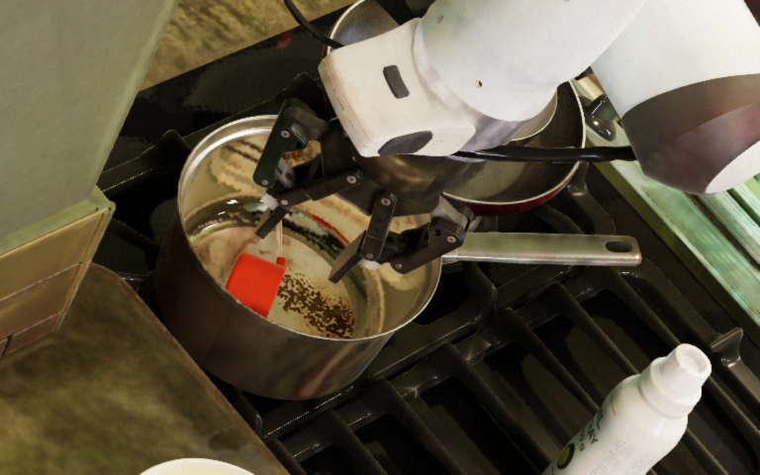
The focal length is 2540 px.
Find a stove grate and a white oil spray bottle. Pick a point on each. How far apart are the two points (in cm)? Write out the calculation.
Stove grate: at (442, 360), depth ≈ 173.5 cm
White oil spray bottle: at (676, 381), depth ≈ 155.9 cm
Difference in the image plane ≈ 13.9 cm
Depth difference = 173.5 - 155.9 = 17.6 cm
Straight-line distance = sqrt(difference in the image plane^2 + depth difference^2) = sqrt(13.9^2 + 17.6^2) = 22.4 cm
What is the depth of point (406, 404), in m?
1.683
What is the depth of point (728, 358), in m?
1.855
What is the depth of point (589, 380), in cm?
183.3
